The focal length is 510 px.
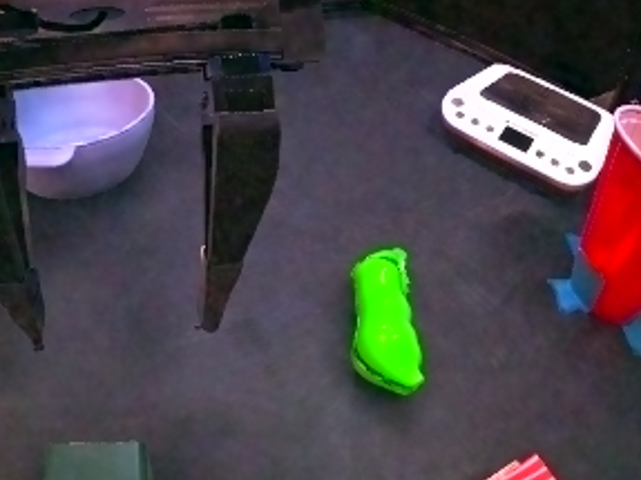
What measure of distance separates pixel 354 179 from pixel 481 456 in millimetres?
218

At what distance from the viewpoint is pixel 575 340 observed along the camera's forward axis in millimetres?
285

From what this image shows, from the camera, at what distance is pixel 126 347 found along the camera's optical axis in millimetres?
236

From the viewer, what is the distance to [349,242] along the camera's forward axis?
322 millimetres

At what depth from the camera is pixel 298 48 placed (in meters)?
0.157

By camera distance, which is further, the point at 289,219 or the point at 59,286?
the point at 289,219

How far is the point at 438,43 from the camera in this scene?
0.663 meters

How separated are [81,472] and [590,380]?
0.860ft

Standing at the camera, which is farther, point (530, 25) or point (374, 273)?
point (530, 25)

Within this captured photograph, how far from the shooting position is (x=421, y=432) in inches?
8.98

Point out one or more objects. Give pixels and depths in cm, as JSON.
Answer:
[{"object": "white appliance", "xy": [532, 144], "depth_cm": 40.5}, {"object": "green pea pod", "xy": [391, 342], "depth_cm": 22.2}]

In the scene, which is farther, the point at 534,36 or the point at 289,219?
the point at 534,36

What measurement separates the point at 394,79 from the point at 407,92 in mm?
33

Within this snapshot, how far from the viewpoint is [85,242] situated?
0.936 feet

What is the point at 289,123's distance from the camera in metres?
0.427

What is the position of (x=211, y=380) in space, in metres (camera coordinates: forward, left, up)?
(0.231, 0.050, -0.067)

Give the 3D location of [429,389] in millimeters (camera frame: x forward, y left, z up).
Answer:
(247, -57, -74)

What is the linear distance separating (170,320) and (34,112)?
0.218 meters
